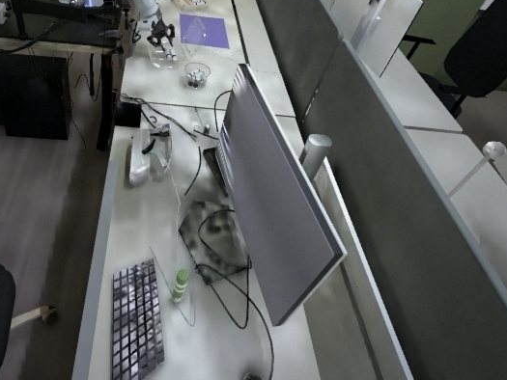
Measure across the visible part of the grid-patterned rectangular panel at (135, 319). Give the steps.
Physical span: about 11.5 cm
Edges: (113, 319), (160, 319)
Apparent span = 160 - 113 = 47 px
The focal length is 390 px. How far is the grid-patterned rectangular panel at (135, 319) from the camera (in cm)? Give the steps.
Distance from the camera = focal length * physical span / apparent span = 390 * 11.5 / 47 = 95.4 cm
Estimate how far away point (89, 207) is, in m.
2.04
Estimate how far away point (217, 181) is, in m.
1.34
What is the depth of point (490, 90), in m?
2.25
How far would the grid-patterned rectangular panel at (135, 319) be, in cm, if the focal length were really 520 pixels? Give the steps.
Distance from the camera = focal length * physical span / apparent span = 520 * 11.5 / 47 = 127.2 cm
